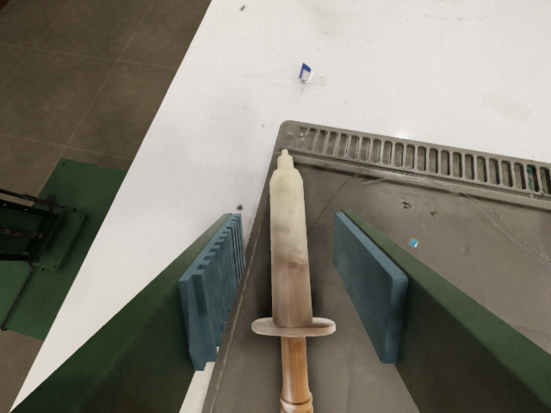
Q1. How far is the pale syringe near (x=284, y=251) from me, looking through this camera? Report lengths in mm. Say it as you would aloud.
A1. Ninety millimetres

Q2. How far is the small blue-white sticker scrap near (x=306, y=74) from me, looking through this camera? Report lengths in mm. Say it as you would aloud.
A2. One hundred thirty millimetres

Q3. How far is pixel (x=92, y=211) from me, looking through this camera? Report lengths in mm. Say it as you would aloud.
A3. Six hundred forty-three millimetres

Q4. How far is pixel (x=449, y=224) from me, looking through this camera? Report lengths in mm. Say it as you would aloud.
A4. One hundred eight millimetres

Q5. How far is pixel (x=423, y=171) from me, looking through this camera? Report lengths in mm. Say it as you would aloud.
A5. One hundred fifteen millimetres

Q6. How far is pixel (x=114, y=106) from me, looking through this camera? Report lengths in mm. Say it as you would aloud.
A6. One thousand ninety-four millimetres

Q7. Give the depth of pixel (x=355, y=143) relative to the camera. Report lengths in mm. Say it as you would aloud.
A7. One hundred twenty-five millimetres

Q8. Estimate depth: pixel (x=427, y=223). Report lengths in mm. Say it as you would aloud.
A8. One hundred eight millimetres

